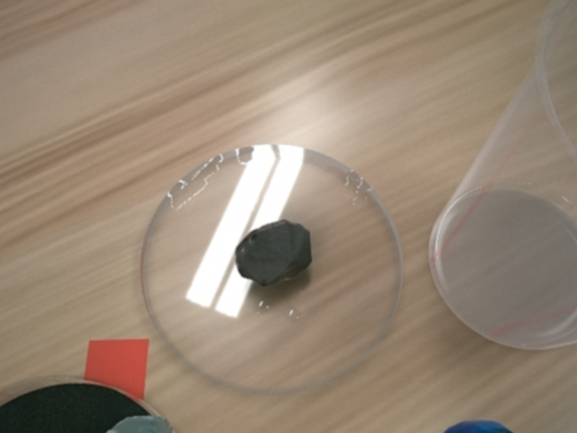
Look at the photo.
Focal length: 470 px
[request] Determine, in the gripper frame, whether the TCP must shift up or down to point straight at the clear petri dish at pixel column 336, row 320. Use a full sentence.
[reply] To aim directly at the clear petri dish at pixel column 336, row 320, the end effector must shift, in its own frame, down.
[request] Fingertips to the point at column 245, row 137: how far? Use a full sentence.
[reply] The straight-line distance between the gripper tips and the point at column 245, row 137 is 5.1 inches.
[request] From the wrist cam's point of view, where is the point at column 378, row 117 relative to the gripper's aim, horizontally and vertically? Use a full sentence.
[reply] To aim the arm at the point at column 378, row 117, jog it 1.4 inches to the right and 1.0 inches up.
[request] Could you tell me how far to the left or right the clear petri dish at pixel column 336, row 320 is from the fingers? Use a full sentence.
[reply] Measured left/right from the fingertips, the clear petri dish at pixel column 336, row 320 sits 0.6 inches to the right.
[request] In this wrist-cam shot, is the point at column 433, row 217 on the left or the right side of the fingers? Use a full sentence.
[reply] In this image, the point at column 433, row 217 sits on the gripper's right.
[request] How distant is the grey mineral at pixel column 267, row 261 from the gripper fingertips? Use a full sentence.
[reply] The grey mineral at pixel column 267, row 261 lies roughly 2.9 inches from the fingertips.
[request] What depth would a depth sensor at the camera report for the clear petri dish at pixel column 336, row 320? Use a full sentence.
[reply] From where the picture was taken, the clear petri dish at pixel column 336, row 320 is about 6.3 inches away.
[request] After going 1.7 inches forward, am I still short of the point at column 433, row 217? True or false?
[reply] true
